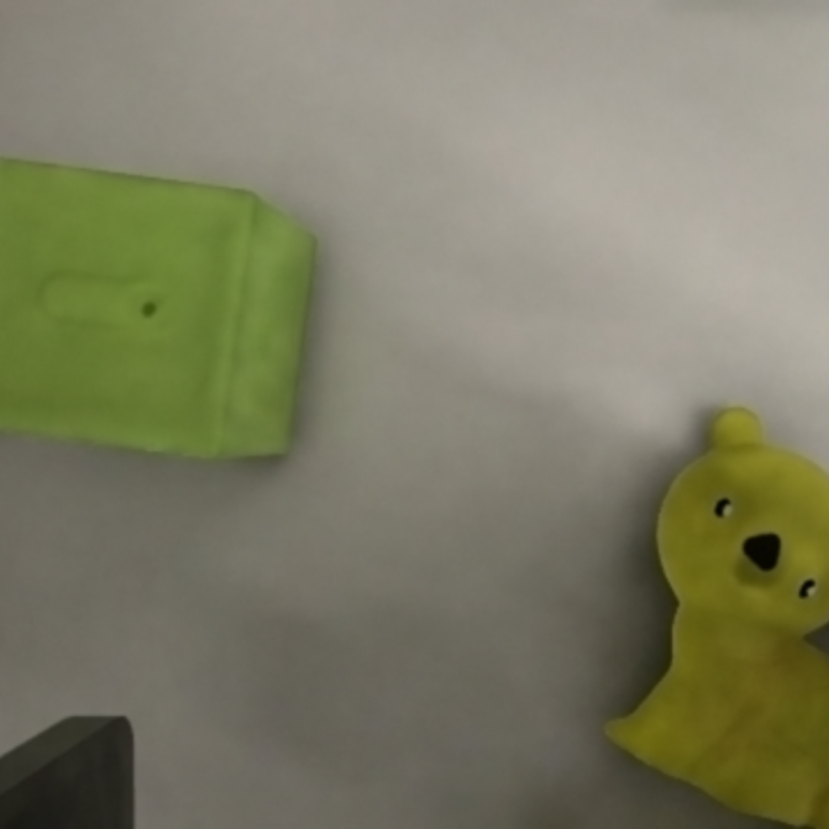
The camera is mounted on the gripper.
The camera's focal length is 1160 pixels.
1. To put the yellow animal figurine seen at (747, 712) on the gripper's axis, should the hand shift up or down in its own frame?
For pointing at the yellow animal figurine seen at (747, 712), the required vertical shift in the tool frame is down.
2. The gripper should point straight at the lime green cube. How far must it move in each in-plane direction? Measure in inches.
Adjust 3.3 inches to the left and 2.0 inches up.
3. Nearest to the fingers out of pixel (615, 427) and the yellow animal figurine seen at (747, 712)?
Pretty sure it's the yellow animal figurine.
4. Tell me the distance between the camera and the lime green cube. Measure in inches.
Around 9.2 inches.
